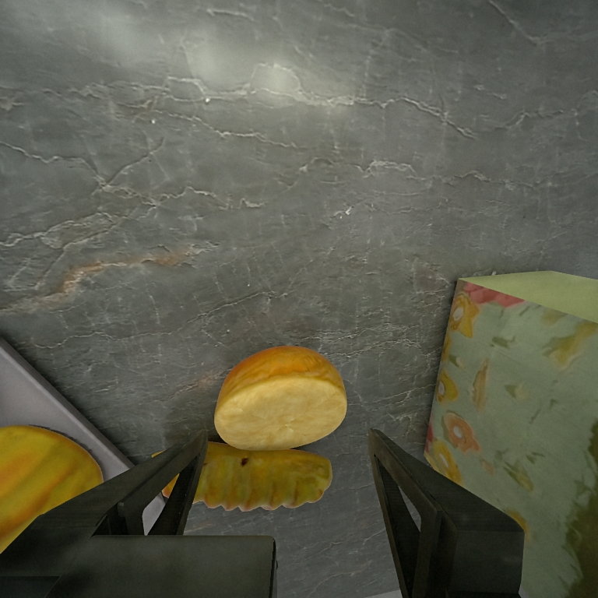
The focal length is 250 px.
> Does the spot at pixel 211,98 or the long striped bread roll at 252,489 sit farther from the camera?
long striped bread roll at 252,489
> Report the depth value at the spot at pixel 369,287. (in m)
0.208
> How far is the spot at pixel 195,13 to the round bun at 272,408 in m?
0.229
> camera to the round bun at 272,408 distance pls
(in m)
0.156
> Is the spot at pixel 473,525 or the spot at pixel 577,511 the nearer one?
spot at pixel 473,525
